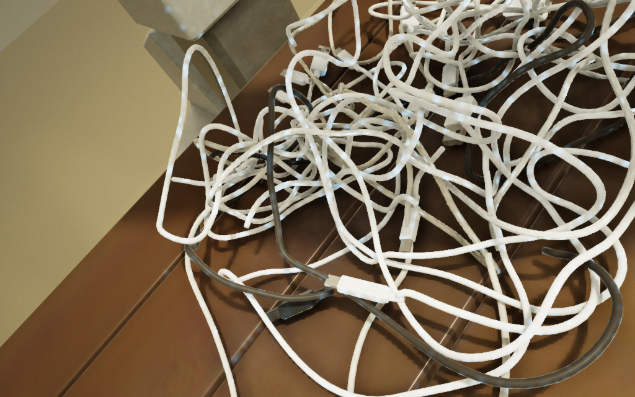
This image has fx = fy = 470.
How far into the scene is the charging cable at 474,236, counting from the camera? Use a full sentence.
The charging cable at 474,236 appears at a camera distance of 202 millimeters.
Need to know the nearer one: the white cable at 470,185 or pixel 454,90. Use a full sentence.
Of the white cable at 470,185 and pixel 454,90, the lower depth value goes to the white cable at 470,185.
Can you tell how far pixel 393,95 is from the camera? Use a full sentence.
Pixel 393,95 lies at roughly 209 millimeters from the camera.
